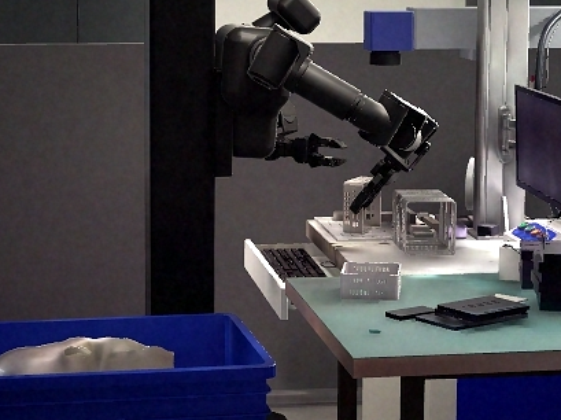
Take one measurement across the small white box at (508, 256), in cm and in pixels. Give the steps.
True size ~ 9.0 cm
Opposite edges: (508, 241), (508, 279)
Size in pixels = 279 - 241 = 38 px
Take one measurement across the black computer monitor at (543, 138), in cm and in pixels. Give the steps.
True size ~ 27.3 cm
Opposite edges: (543, 92), (543, 200)
Size in pixels = 200 - 92 = 108 px
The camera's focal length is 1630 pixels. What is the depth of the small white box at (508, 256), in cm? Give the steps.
Depth = focal length * true size / size in pixels = 1630 * 9.0 / 38 = 386.1 cm
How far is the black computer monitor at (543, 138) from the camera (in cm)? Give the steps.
Depth = focal length * true size / size in pixels = 1630 * 27.3 / 108 = 412.0 cm
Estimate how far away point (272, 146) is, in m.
4.078
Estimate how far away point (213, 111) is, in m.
4.036
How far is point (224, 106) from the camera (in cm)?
403.2
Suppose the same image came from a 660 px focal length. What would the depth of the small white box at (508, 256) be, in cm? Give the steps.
Depth = focal length * true size / size in pixels = 660 * 9.0 / 38 = 156.3 cm
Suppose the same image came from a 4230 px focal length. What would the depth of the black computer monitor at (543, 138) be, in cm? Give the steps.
Depth = focal length * true size / size in pixels = 4230 * 27.3 / 108 = 1069.2 cm
